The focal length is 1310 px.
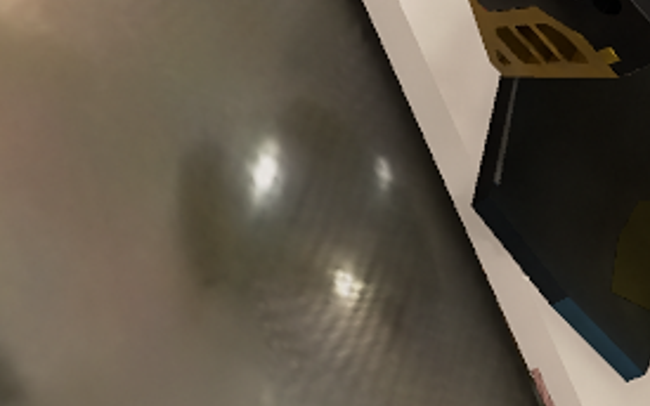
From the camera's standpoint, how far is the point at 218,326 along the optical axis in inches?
10.43

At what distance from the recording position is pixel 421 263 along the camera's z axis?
30.8 centimetres

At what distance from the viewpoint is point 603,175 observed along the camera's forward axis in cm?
33.1

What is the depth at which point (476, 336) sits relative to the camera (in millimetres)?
310

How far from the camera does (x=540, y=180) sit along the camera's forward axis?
312 millimetres

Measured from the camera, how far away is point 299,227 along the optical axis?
0.972 ft

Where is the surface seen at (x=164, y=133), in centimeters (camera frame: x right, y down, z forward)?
(-3.3, -1.4, 27.4)

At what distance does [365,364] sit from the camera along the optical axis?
0.285 meters

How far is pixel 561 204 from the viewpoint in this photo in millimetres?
314

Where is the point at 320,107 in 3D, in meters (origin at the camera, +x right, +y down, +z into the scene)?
(-0.001, -0.022, 0.307)

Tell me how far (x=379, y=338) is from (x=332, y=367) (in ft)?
0.053

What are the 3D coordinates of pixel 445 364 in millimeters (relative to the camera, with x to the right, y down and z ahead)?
(28, 37, 300)

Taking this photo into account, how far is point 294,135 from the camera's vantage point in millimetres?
300
